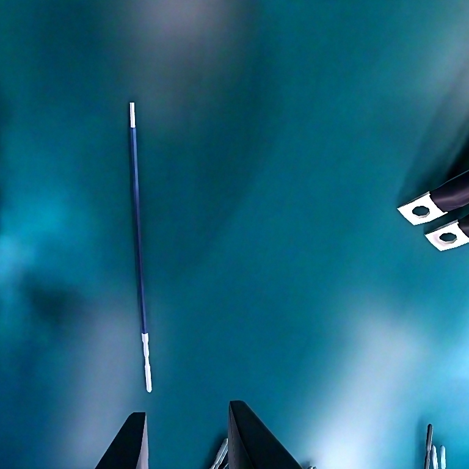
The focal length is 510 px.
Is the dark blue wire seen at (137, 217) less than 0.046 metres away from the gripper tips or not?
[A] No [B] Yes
[A]
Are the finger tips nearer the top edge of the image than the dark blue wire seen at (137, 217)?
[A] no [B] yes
[A]
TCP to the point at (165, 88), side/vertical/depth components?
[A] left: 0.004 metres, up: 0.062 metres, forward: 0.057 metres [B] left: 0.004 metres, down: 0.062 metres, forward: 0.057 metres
[A]
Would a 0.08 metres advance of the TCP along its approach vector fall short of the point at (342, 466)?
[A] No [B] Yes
[A]
